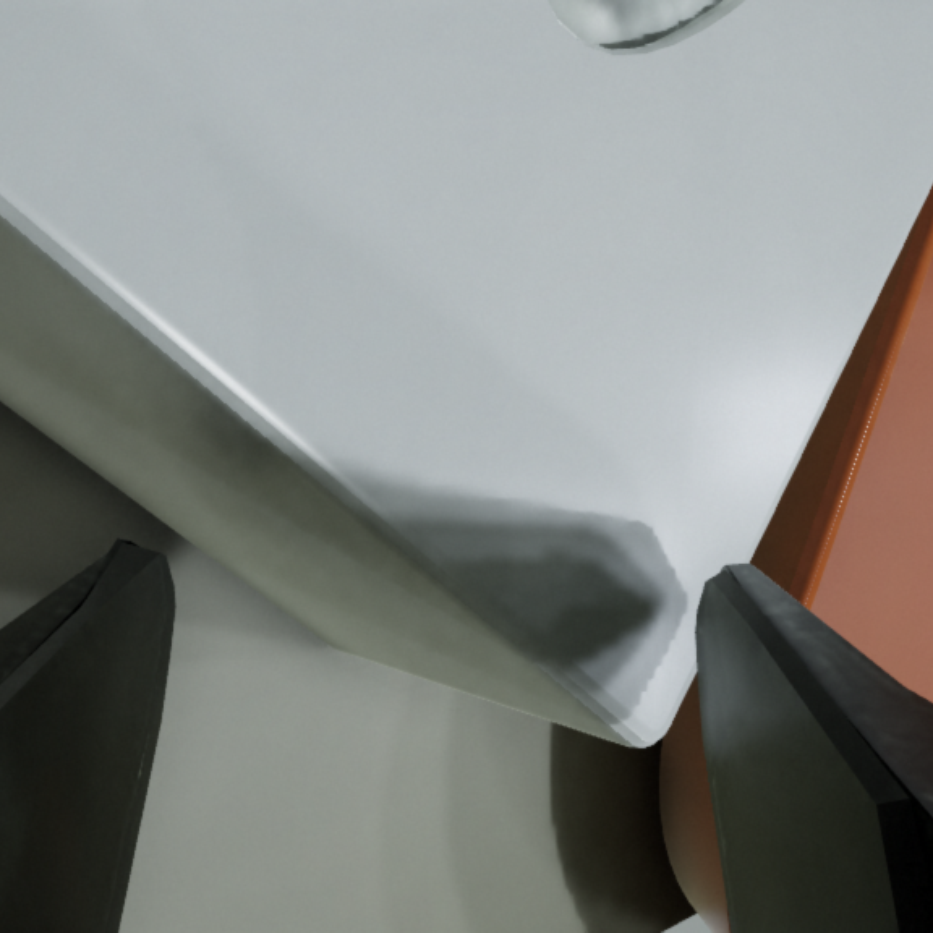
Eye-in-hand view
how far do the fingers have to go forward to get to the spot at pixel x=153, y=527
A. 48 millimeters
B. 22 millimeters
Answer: B
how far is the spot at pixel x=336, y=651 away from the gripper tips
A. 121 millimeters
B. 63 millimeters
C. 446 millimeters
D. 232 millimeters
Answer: B
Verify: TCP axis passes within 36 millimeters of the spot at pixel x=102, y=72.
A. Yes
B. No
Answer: B
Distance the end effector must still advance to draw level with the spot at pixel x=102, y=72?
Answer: 8 millimeters
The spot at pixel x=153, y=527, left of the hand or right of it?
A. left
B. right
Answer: A
